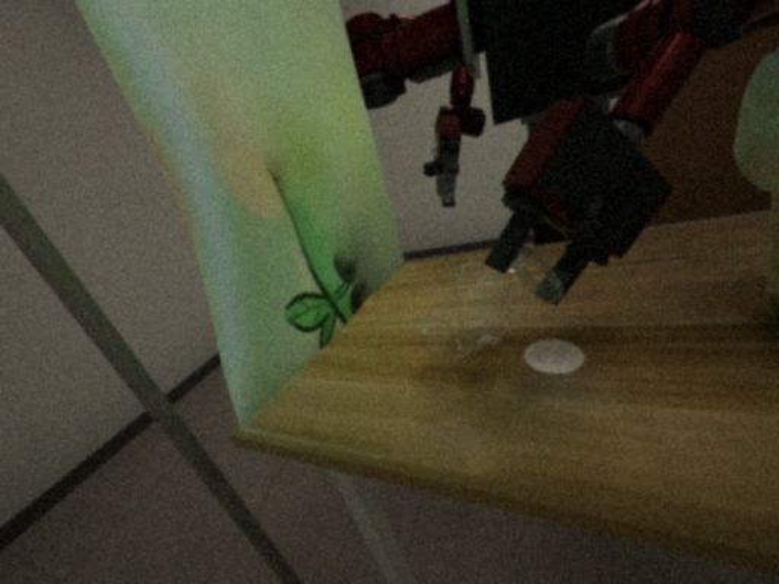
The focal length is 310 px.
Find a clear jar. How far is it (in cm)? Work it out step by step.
Position in the image: (492, 317)
Edge pixels: (424, 343), (551, 267)
Apparent span = sqrt((551 - 424)^2 + (343 - 267)^2) = 148 px
Actual span ≈ 16.9 cm
Depth = focal length * actual span / apparent span = 310 * 16.9 / 148 = 35.4 cm
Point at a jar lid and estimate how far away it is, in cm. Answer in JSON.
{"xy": [550, 358], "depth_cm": 37.5}
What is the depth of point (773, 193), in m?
0.318
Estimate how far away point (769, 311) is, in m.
0.352
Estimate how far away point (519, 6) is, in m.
0.569
